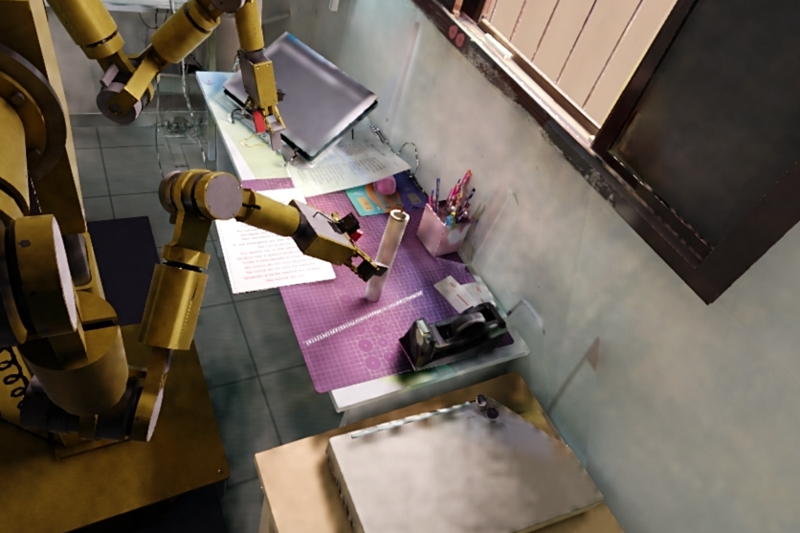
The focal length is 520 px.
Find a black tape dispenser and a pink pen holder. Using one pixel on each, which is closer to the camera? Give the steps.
Black tape dispenser: at (463, 344), depth ≈ 101.9 cm
Pink pen holder: at (434, 234), depth ≈ 120.7 cm
Compare the depths: 101.9 < 120.7
Answer: black tape dispenser
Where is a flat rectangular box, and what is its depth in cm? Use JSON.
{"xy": [462, 505], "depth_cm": 87.6}
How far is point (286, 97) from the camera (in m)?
1.381
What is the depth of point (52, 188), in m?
0.621
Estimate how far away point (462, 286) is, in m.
1.192
